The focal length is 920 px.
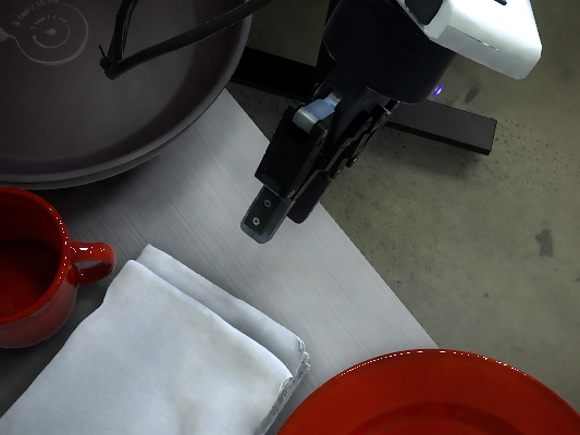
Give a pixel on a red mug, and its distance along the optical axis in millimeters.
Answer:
[24, 293], 643 millimeters

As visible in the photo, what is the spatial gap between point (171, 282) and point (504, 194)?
1216 millimetres

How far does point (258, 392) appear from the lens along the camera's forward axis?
60.0 cm

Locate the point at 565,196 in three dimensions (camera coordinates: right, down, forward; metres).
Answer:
(0.529, -0.041, 1.755)

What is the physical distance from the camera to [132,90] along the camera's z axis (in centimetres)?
71.0

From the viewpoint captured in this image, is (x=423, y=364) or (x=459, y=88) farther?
(x=459, y=88)

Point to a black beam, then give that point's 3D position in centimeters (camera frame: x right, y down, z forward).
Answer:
[469,124], at (33.6, -17.4, 171.3)

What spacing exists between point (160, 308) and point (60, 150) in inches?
5.93

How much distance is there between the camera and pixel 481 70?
185.0cm

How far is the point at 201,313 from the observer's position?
0.63m

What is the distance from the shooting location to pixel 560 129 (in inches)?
71.29

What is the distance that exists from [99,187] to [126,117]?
2.32 inches

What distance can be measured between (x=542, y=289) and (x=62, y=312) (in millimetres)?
1227

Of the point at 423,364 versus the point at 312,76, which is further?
the point at 312,76

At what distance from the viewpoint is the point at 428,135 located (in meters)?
1.71

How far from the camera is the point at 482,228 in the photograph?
1.72 m

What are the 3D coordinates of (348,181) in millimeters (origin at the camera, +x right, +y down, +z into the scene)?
(111, -69, 1732)

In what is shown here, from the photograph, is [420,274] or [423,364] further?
[420,274]

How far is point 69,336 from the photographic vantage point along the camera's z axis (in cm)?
63.9
